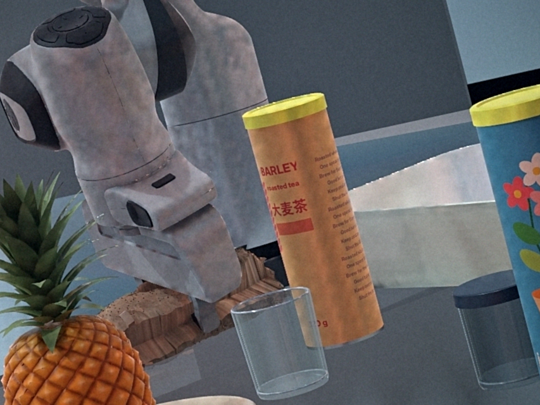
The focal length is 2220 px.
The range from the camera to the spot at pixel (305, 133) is 1.76 m.
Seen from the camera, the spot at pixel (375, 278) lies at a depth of 1.96 m.
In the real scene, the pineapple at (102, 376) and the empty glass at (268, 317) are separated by 0.20 m, point to point.
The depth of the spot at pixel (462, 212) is 1.84 m.
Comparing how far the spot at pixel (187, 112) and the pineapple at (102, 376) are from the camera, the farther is the spot at pixel (187, 112).
